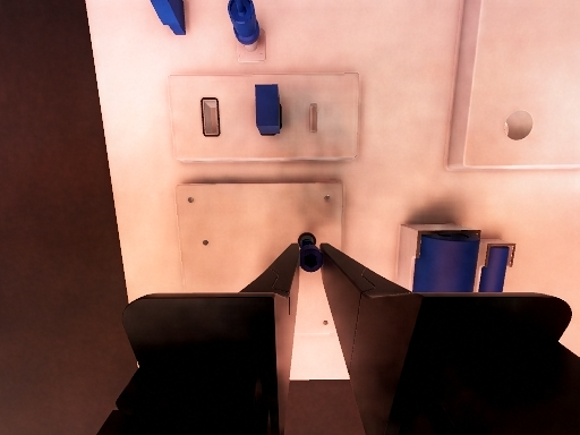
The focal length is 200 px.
- Let me know the depth of the thin blue rod seen at (489,284).
a. 27.0 cm b. 108.8 cm c. 54.2 cm d. 13.4 cm
- d.
- how far away is the small blue stepped cylinder seen at (236,8) from the camera in this shot
a. 52.4 cm b. 30.1 cm c. 9.9 cm d. 17.3 cm
- c.
- Report the depth value at the spot at pixel (14,137).
a. 13.9 cm b. 23.4 cm
- a.
- The spot at pixel (126,139) further away than the spot at pixel (3,418)?
a. No b. Yes
- a.
- How far from the camera would you say the spot at pixel (126,197) is?
a. 13.9 cm b. 9.4 cm
- a.
- Does the spot at pixel (70,176) fall at a range of less than 8 cm from the camera?
a. Yes b. No
- b.
- What distance is there between the small blue stepped cylinder seen at (236,8) and the thin blue rod seen at (489,284)?
a. 22.5 cm b. 7.9 cm c. 13.4 cm
- a.
